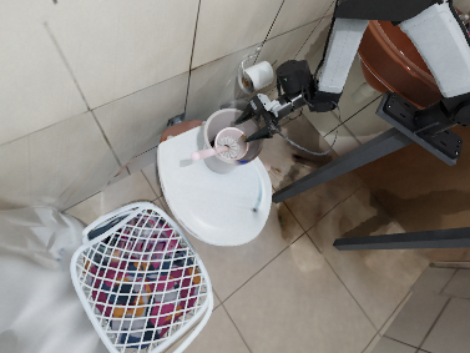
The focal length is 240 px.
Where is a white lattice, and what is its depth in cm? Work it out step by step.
Position in the image: (94, 316)
Edge pixels: (102, 217), (182, 351)
Size in pixels = √((182 − 102)² + (351 − 217)²) = 156 px
Real size ≈ 47.7 cm
Distance = focal length × real size ÷ size in pixels = 240 × 47.7 ÷ 156 = 73.4 cm
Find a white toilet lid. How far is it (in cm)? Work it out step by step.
Position in the image: (213, 218)
Edge pixels: (189, 130), (245, 242)
Size in pixels = √((245 − 189)² + (242 − 130)²) = 125 px
Real size ≈ 43.8 cm
Distance = focal length × real size ÷ size in pixels = 240 × 43.8 ÷ 125 = 84.1 cm
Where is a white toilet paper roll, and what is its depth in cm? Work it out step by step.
Position in the image: (257, 71)
Edge pixels: (239, 85), (272, 68)
Size in pixels = √((272 − 239)² + (85 − 68)²) = 37 px
Real size ≈ 13.6 cm
Distance = focal length × real size ÷ size in pixels = 240 × 13.6 ÷ 37 = 88.2 cm
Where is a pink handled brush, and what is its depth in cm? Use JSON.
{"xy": [225, 149], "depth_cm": 72.6}
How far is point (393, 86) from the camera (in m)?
0.682
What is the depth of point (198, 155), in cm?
50.6
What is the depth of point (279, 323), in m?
1.092
